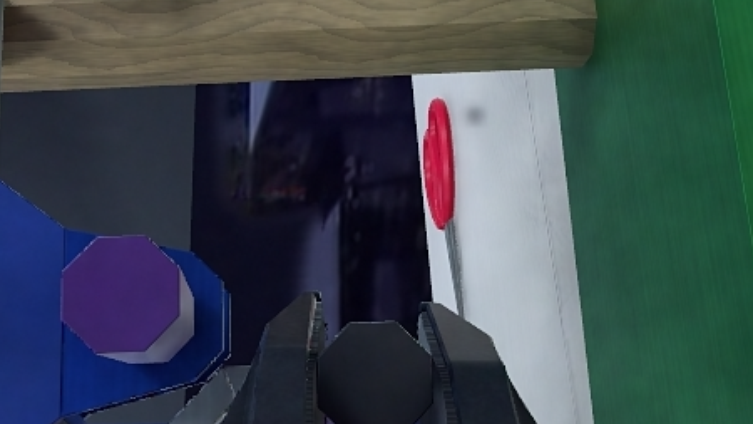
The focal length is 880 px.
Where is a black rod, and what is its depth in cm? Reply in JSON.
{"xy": [387, 362], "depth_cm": 10.7}
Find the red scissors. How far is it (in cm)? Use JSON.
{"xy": [444, 186], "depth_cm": 54.3}
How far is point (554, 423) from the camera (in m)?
0.33
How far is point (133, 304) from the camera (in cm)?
11.4
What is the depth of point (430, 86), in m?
0.64
